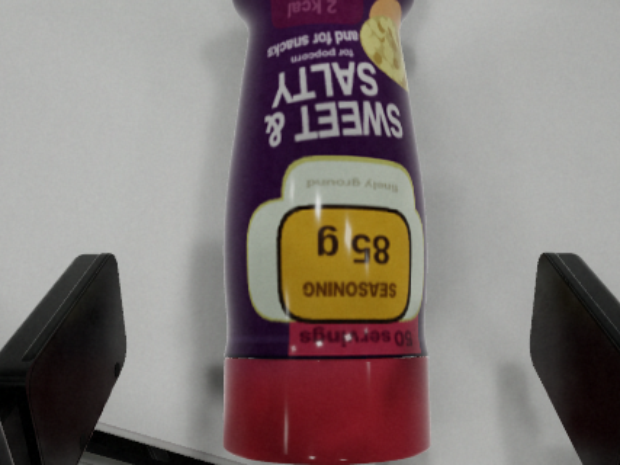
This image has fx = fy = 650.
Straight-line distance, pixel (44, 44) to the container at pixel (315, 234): 12 cm.
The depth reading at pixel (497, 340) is 18 cm.
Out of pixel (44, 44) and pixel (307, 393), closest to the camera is pixel (307, 393).
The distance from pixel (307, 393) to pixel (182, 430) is 6 cm.
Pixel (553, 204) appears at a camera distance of 19 cm.
